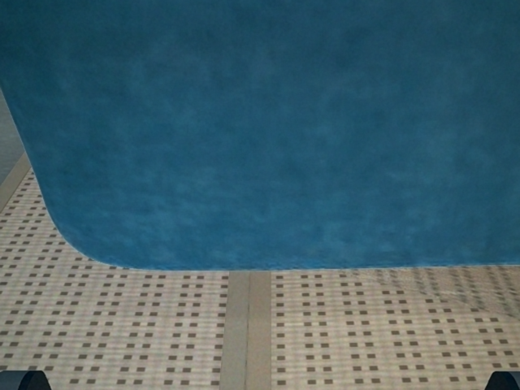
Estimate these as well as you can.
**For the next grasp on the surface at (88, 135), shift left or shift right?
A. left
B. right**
A.

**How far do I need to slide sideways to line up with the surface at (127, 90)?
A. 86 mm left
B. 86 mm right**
A.

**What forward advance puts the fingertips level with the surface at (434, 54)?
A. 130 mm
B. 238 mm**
B.

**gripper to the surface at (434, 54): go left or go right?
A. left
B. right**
B.

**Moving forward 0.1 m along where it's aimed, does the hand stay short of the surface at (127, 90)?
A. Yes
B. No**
A.

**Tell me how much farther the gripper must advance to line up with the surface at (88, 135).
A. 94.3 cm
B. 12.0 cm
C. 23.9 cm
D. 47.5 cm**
C.

